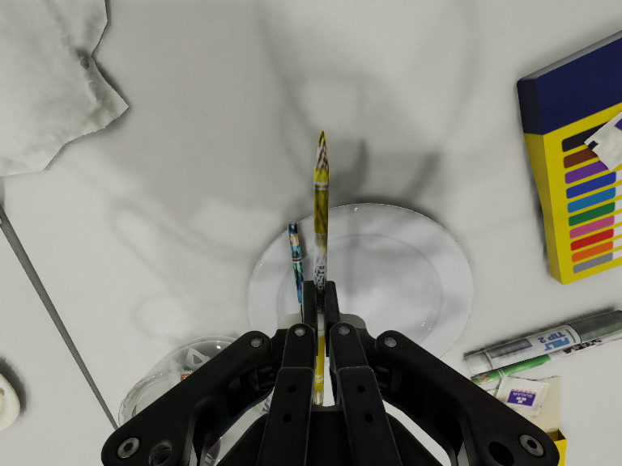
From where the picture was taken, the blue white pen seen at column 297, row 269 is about 205 millimeters away.
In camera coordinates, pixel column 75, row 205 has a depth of 206 millimeters.
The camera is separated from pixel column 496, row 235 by 215 millimeters.
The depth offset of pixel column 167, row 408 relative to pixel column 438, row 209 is -121 millimeters.
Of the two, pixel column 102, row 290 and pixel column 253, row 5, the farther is pixel column 102, row 290.
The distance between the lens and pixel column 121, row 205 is 206 millimeters.
